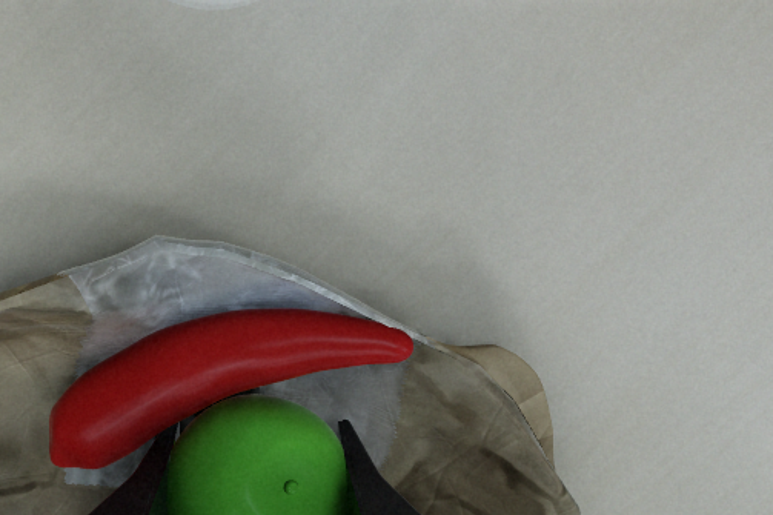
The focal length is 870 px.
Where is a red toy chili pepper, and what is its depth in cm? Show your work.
Position in the image: (134, 392)
Edge pixels: (49, 427), (358, 317)
Span in the image = √((358 - 49)² + (427 - 317)²) = 328 px
True span ≈ 7.6 cm
Distance = focal length · true span / span in the image = 870 · 7.6 / 328 = 20.2 cm
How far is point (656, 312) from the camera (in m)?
0.242
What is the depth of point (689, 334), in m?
0.245
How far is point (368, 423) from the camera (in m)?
0.227
